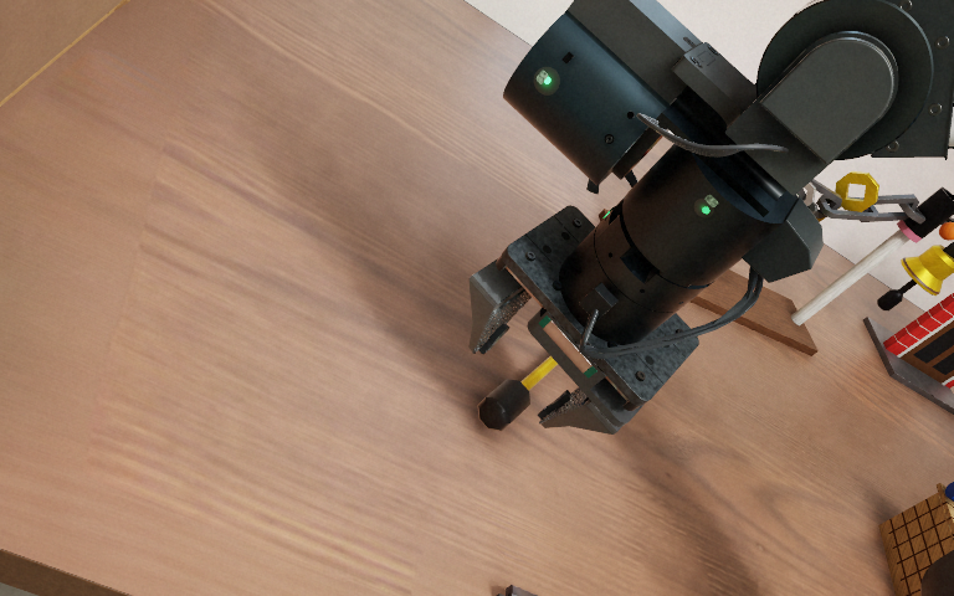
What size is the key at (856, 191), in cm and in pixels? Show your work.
Real size: about 3.7 cm
Opposite edges: (844, 175), (868, 207)
Size in pixels = sqrt((868 - 844)^2 + (207 - 175)^2) = 40 px
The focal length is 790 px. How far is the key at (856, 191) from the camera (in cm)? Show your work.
Distance from the camera = focal length * real size / size in pixels = 790 * 3.7 / 40 = 73.1 cm
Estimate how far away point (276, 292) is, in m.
0.467
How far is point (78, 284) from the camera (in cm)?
39.4
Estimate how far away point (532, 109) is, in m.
0.342
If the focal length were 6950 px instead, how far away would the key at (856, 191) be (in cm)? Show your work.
Distance from the camera = focal length * real size / size in pixels = 6950 * 3.7 / 40 = 642.9 cm
